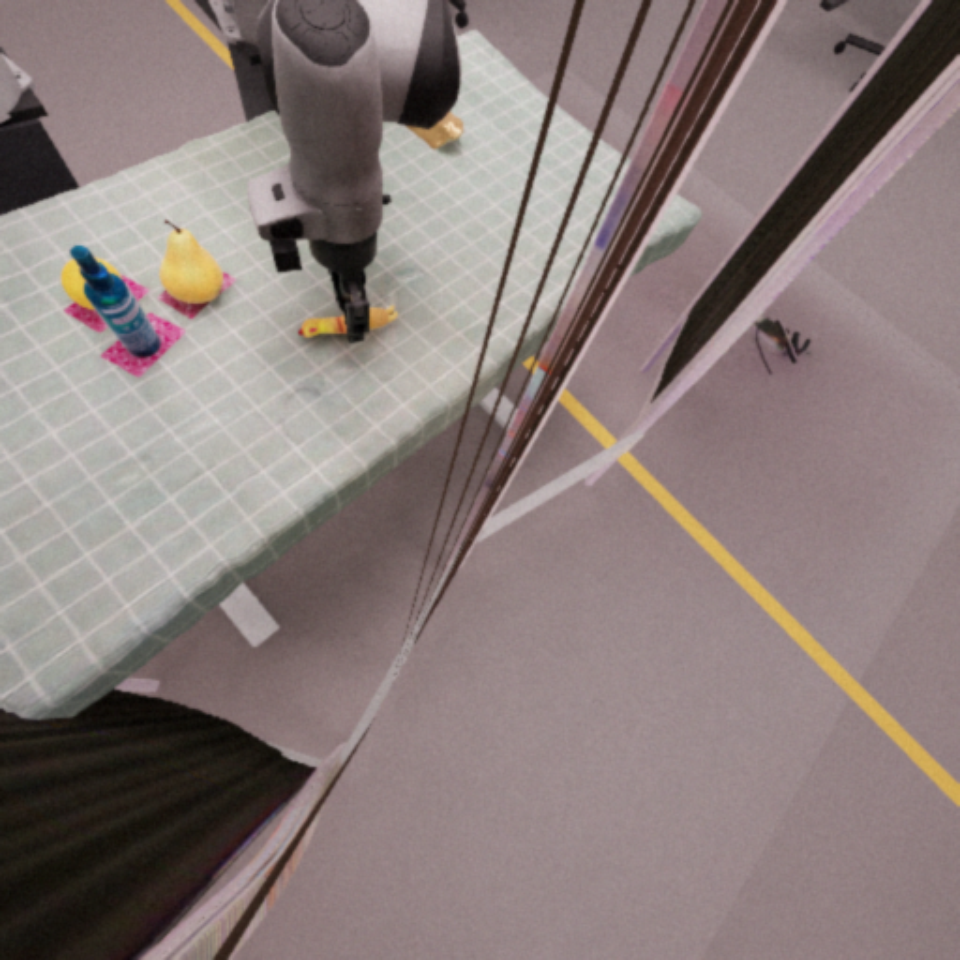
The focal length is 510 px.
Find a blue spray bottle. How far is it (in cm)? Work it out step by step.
Position in the image: (104, 300)
Edge pixels: (104, 320), (134, 297)
Span in the image = √((134 - 104)² + (320 - 297)²) = 38 px
Actual span ≈ 4.1 cm
Distance from the camera = focal length × actual span / span in the image = 510 × 4.1 / 38 = 55.0 cm
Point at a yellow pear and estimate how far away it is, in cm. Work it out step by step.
Position in the image: (184, 272)
Edge pixels: (187, 303), (195, 240)
Span in the image = √((195 - 187)² + (303 - 240)²) = 64 px
Actual span ≈ 7.8 cm
Distance from the camera = focal length × actual span / span in the image = 510 × 7.8 / 64 = 62.2 cm
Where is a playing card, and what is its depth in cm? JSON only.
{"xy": [128, 360], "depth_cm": 63.8}
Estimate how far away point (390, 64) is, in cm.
46.2
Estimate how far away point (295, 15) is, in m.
0.38
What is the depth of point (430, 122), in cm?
51.4
